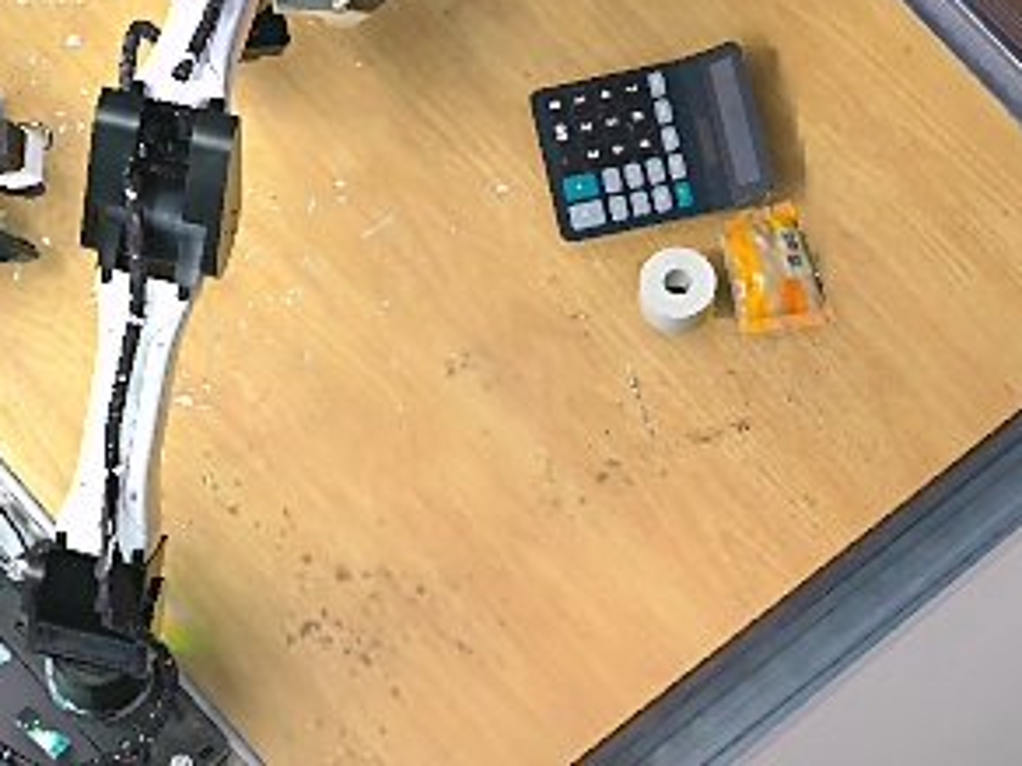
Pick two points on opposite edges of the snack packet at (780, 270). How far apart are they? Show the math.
Actual size ~ 5.8 cm
Opposite edges: (731, 285), (811, 262)
Size in the image = sqrt((811 - 731)**2 + (285 - 262)**2) = 83 px
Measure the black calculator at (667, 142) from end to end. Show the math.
Actual size ~ 15.2 cm
Opposite edges: (546, 173), (759, 120)
Size in the image = sqrt((759 - 546)**2 + (173 - 120)**2) = 219 px
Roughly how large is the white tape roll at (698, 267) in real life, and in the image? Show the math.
Actual size ~ 6.0 cm
Opposite edges: (677, 248), (677, 335)
Size in the image = 335 - 248 = 87 px
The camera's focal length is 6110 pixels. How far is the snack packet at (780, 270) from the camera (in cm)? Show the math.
Distance = focal length * actual size / size in the image = 6110 * 5.8 / 83 = 427.0 cm
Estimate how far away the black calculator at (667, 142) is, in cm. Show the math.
Distance = focal length * actual size / size in the image = 6110 * 15.2 / 219 = 424.1 cm
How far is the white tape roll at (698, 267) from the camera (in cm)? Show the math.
Distance = focal length * actual size / size in the image = 6110 * 6.0 / 87 = 421.4 cm
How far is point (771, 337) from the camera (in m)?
4.18
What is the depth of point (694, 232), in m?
4.22
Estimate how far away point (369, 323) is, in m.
4.19
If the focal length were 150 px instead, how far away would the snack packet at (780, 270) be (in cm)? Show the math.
Distance = focal length * actual size / size in the image = 150 * 5.8 / 83 = 10.5 cm
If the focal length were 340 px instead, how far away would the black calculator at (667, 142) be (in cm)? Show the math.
Distance = focal length * actual size / size in the image = 340 * 15.2 / 219 = 23.6 cm
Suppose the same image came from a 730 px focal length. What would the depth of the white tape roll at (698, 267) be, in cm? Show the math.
Distance = focal length * actual size / size in the image = 730 * 6.0 / 87 = 50.3 cm
